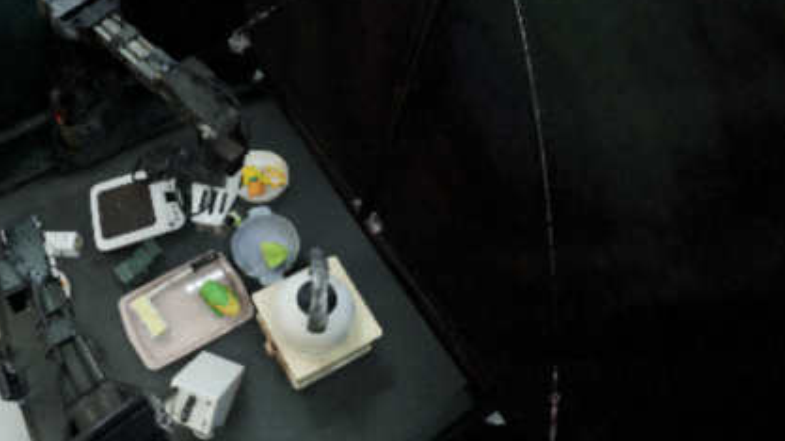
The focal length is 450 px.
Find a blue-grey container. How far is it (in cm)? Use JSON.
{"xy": [245, 244], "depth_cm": 80.5}
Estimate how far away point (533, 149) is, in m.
0.45
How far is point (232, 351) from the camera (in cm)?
70.6
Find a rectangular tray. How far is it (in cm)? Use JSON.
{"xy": [179, 300], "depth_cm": 73.2}
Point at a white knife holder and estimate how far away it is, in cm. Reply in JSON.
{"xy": [221, 385], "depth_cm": 58.0}
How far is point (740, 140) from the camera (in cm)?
24.9
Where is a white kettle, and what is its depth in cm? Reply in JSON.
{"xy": [300, 334], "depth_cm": 58.6}
